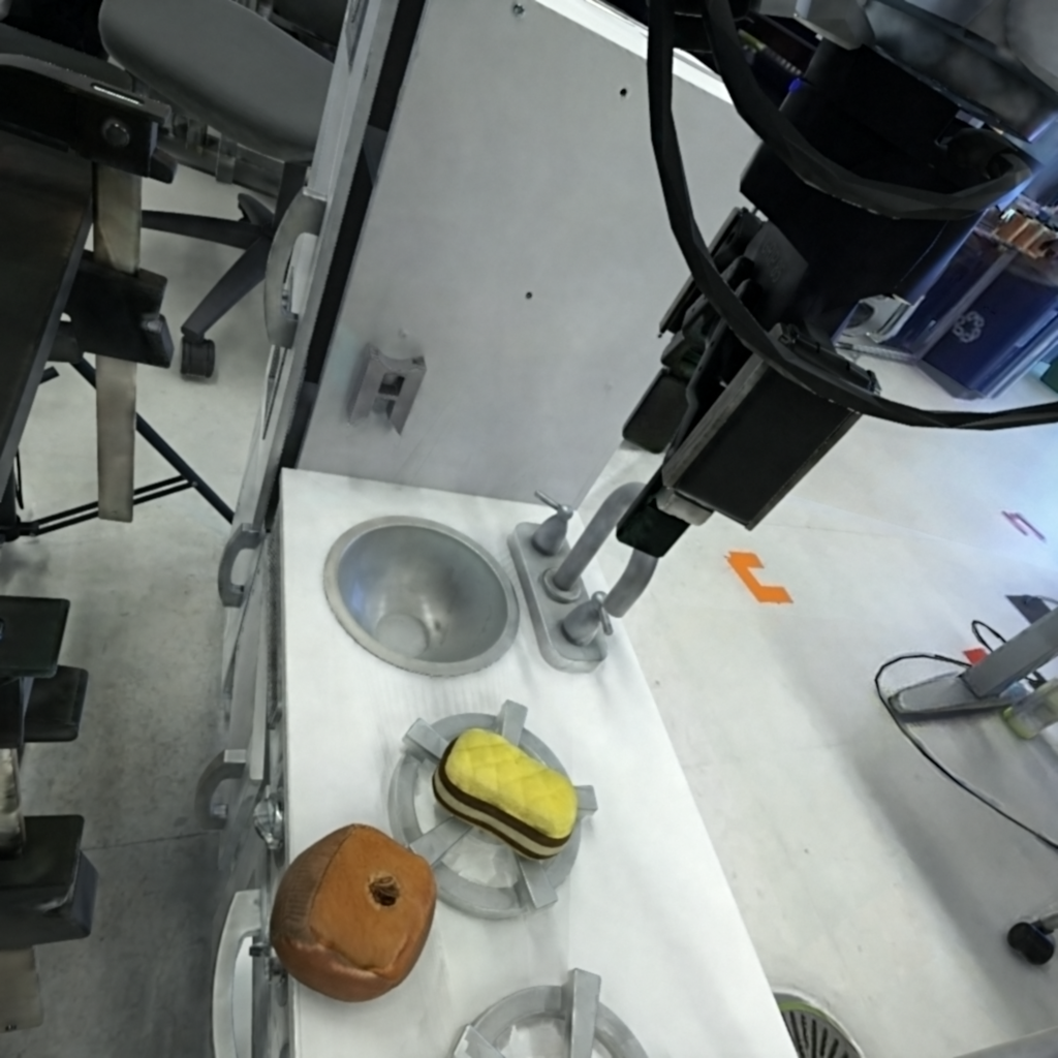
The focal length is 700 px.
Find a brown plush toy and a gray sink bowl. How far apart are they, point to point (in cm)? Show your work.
Brown plush toy: at (349, 880), depth ≈ 34.3 cm
Gray sink bowl: at (440, 612), depth ≈ 63.8 cm
Gap across the image ≈ 9.7 cm
Depth gap = 63.8 - 34.3 = 29.5 cm
Distance = sqrt(gap across the image^2 + depth gap^2) = sqrt(9.7^2 + 29.5^2) = 31.1 cm
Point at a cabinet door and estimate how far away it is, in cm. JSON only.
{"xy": [242, 741], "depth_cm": 58.3}
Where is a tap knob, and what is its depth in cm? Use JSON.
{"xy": [553, 538], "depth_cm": 63.4}
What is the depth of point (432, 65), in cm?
41.4
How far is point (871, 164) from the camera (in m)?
0.192
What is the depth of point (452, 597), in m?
0.641
